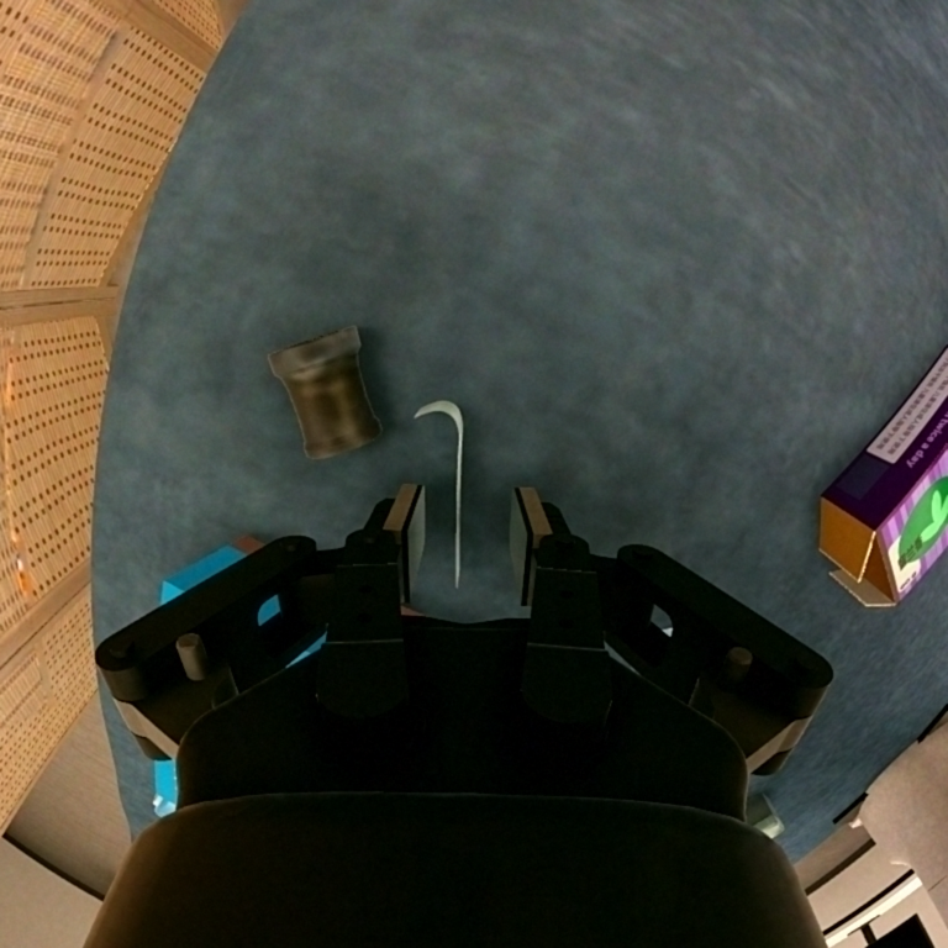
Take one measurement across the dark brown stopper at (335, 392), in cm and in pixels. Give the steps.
Physical size ≈ 2.3 cm
Edges: (293, 407), (364, 383)
Apparent size = √((364 - 293)² + (407 - 383)²) = 75 px
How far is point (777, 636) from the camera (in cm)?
7.5
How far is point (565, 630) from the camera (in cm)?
7.3
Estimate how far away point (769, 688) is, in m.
0.067
